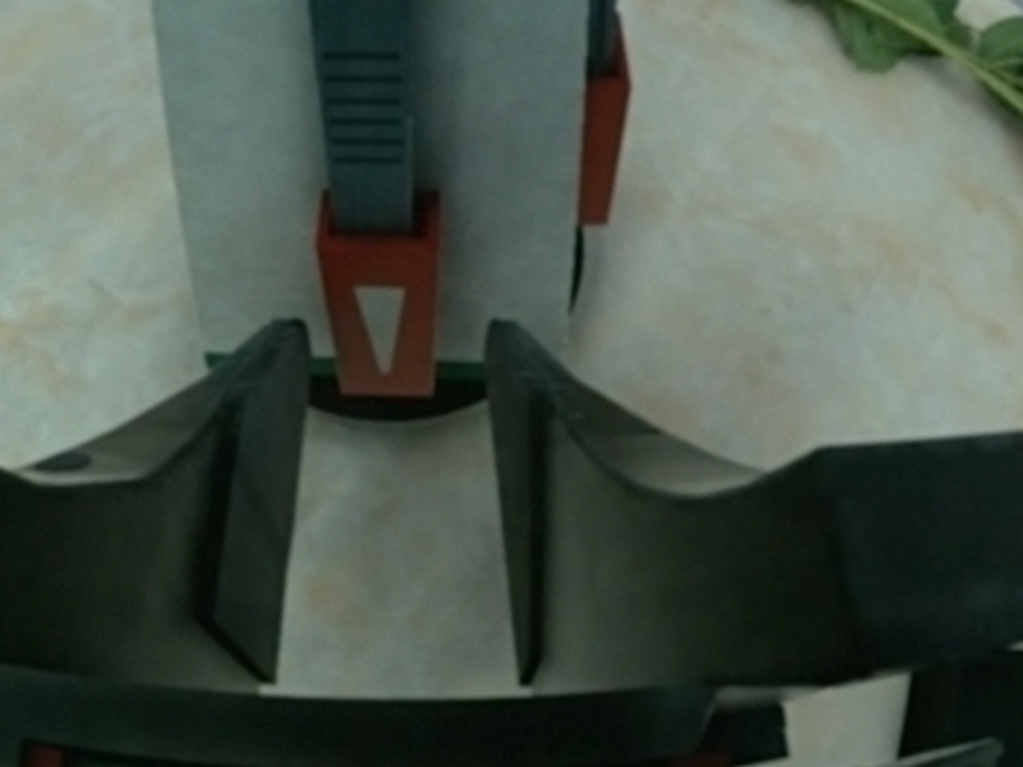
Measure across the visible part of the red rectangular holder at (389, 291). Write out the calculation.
Physical span ≈ 2.1 cm
Edges: (322, 290), (438, 293)
Span in pixels = sqrt((438 - 322)^2 + (293 - 290)^2) = 116 px
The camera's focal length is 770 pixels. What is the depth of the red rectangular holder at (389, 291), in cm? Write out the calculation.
Distance = focal length * physical span / span in pixels = 770 * 2.1 / 116 = 13.9 cm
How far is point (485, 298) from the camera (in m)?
0.162
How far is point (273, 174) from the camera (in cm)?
12.9
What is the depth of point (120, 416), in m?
0.211
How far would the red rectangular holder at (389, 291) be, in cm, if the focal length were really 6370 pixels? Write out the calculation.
Distance = focal length * physical span / span in pixels = 6370 * 2.1 / 116 = 115.3 cm
